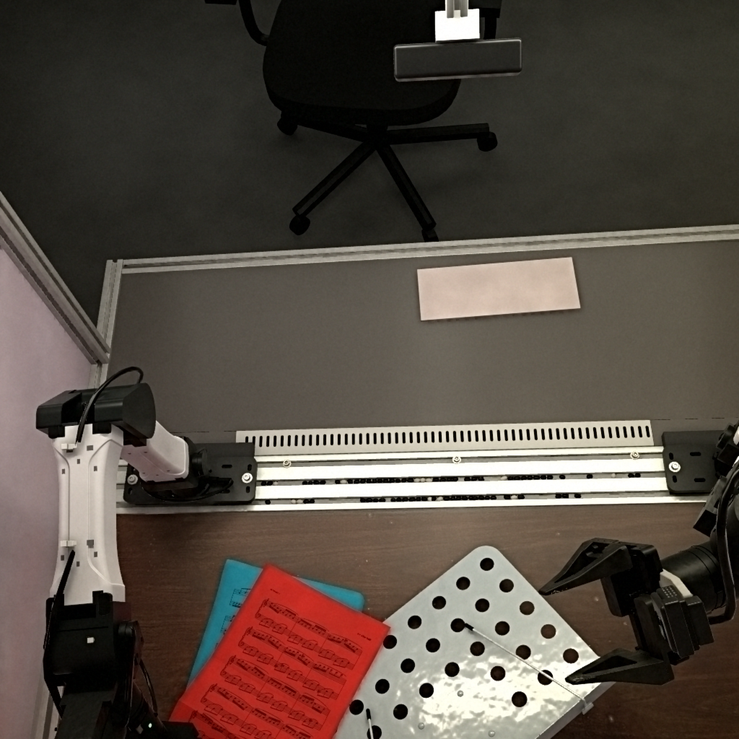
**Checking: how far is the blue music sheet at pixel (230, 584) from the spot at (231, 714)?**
0.6 feet

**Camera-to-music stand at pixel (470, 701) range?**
3.8 feet

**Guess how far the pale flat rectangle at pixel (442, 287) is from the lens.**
5.0 feet

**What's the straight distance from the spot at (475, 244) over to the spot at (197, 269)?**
1.6 feet

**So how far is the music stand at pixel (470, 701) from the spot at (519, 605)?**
0.5 feet

